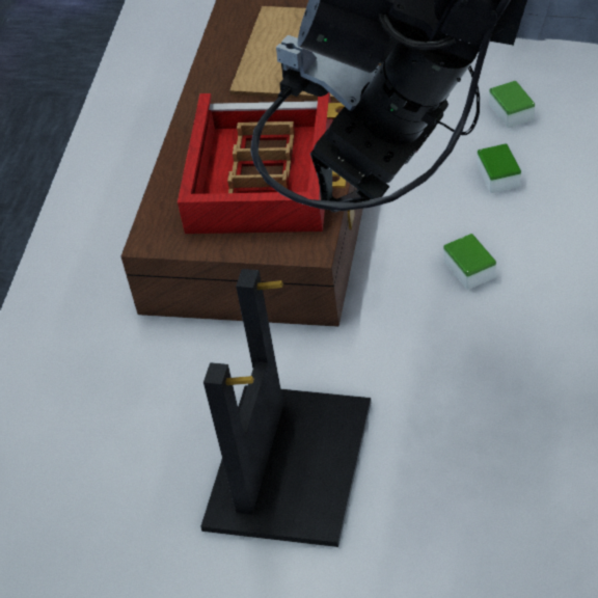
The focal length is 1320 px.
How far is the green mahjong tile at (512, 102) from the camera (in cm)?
163.3
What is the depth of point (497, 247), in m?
1.462
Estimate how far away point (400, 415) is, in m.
1.309
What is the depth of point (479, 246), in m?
1.427
